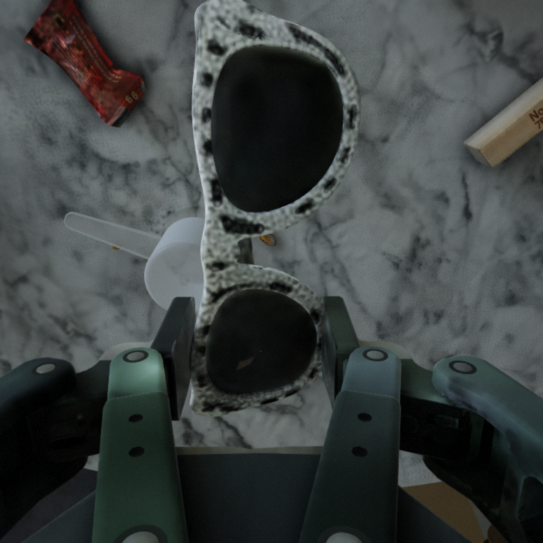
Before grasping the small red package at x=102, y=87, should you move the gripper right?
No.

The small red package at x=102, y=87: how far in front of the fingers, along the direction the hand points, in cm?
13.5 cm.

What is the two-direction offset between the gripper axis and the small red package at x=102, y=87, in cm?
Left 8.8 cm and up 7.7 cm.

